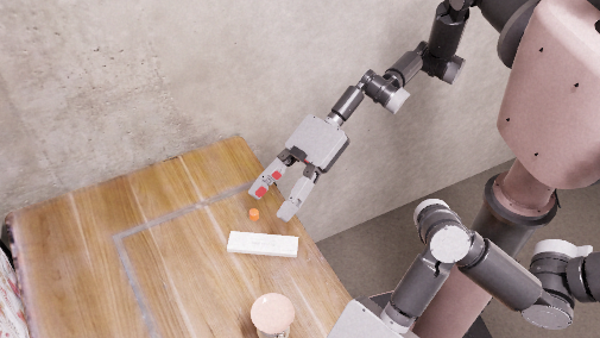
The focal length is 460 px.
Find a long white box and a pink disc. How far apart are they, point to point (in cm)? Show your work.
Long white box: at (238, 241), depth ~ 127.1 cm
Pink disc: at (275, 318), depth ~ 104.9 cm
Difference across the image ~ 19.6 cm
Depth difference = 127.1 - 104.9 = 22.2 cm
Distance = sqrt(difference across the image**2 + depth difference**2) = sqrt(19.6**2 + 22.2**2) = 29.6 cm
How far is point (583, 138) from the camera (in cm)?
77.3
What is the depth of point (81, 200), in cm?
137.3
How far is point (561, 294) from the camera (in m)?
0.73
